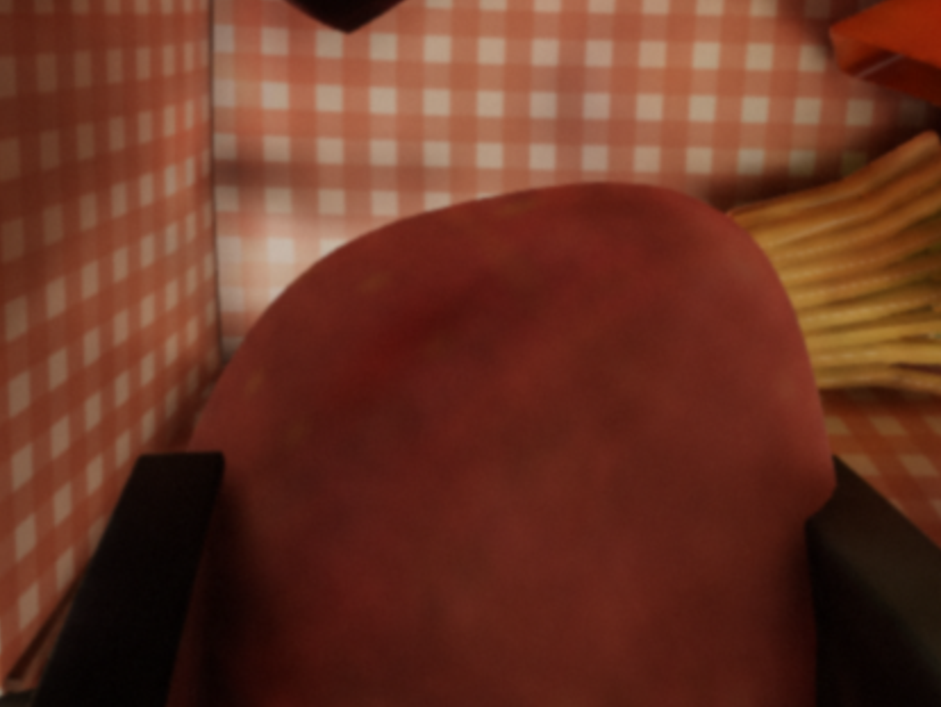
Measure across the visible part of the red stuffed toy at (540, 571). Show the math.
Real size ≈ 3.5 cm
Endpoints: (214, 571), (809, 571)
Apparent size = 809 - 214 = 595 px
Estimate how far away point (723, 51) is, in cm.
21.7
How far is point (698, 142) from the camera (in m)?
0.220
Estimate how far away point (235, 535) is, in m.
0.067
